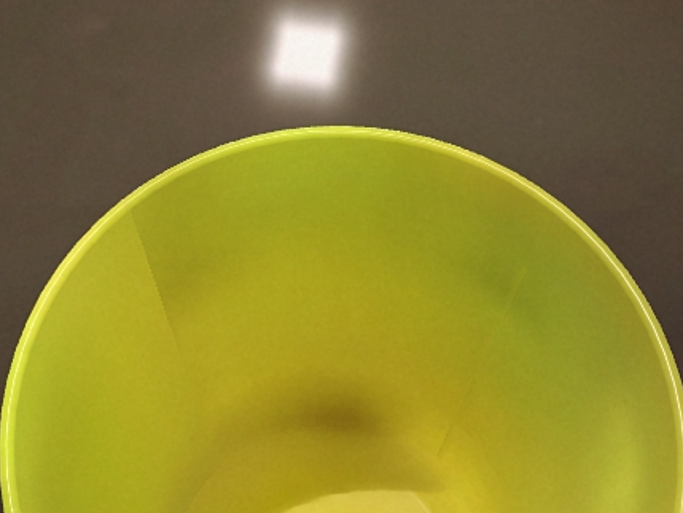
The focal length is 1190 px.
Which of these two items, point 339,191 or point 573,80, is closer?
point 339,191

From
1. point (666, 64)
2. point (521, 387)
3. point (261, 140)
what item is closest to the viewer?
point (261, 140)

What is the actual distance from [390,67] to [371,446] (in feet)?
0.283

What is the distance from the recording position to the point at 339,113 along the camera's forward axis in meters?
0.251

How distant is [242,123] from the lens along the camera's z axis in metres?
0.249

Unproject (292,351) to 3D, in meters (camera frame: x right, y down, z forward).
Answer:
(-0.008, 0.015, 0.192)

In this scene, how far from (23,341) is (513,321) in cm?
6.7

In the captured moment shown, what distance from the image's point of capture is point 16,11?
260 millimetres

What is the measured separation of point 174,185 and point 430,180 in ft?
0.108

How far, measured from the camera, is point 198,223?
6.10 inches

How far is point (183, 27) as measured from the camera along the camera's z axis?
260 millimetres

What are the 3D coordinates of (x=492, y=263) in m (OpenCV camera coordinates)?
(0.020, 0.001, 0.160)

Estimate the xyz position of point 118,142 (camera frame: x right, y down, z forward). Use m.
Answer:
(-0.046, -0.024, 0.246)

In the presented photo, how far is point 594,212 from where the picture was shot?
242 mm

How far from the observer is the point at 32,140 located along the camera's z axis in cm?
24.5

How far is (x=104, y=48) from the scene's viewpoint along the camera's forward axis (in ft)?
0.841

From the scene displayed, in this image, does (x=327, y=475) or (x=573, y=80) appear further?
(x=573, y=80)

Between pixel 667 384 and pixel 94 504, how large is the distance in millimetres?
76

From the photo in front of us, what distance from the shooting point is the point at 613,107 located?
0.835 feet

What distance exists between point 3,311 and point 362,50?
0.094 meters

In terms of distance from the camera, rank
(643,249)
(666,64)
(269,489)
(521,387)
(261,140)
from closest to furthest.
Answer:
(261,140), (521,387), (269,489), (643,249), (666,64)

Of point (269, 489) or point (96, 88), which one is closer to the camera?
point (269, 489)
